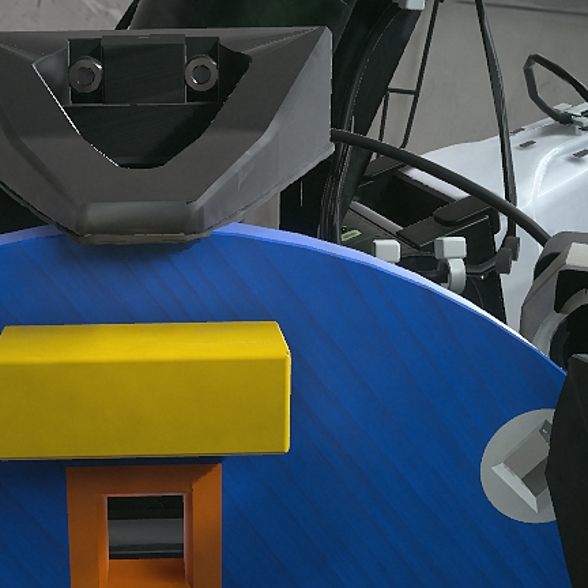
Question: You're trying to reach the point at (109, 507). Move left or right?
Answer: left

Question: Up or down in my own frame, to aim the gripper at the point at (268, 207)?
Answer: down

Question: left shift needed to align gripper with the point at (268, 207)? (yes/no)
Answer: No.

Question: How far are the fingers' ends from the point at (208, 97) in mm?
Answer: 92

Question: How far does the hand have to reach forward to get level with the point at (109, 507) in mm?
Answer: 83

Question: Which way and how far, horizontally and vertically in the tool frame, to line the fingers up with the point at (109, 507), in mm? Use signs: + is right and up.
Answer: (-18, -84)

